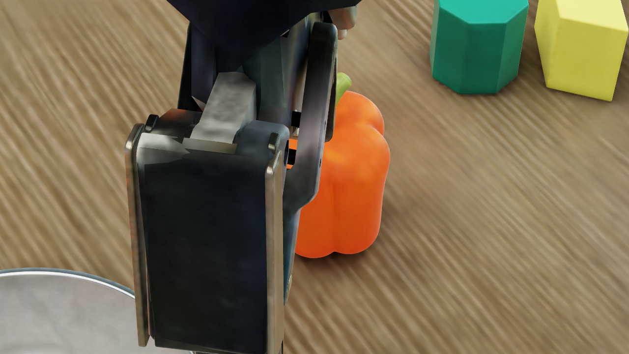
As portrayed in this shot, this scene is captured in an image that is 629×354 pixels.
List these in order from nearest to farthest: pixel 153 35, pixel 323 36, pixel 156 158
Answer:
pixel 156 158, pixel 323 36, pixel 153 35

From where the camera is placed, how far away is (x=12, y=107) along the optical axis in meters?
0.56

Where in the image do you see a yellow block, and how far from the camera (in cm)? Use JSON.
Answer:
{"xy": [569, 64], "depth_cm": 55.9}

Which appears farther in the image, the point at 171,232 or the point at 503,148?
the point at 503,148

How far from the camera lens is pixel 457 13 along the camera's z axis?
54.3cm

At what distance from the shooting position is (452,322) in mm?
491

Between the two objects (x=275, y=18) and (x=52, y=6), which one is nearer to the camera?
(x=275, y=18)

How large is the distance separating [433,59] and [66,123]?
0.513ft

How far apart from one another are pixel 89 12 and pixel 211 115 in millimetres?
337

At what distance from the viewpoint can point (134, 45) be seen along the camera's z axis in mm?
589

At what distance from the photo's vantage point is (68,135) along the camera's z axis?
0.55 meters

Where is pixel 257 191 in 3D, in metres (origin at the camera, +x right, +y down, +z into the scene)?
(-0.012, 0.003, 0.272)

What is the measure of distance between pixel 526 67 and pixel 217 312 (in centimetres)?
31.7

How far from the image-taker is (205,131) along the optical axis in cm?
27.5

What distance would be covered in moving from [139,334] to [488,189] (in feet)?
0.83

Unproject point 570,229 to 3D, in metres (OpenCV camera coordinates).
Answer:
(0.099, 0.020, 0.521)

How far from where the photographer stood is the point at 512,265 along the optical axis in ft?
1.67

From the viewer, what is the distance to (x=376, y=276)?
0.51 meters
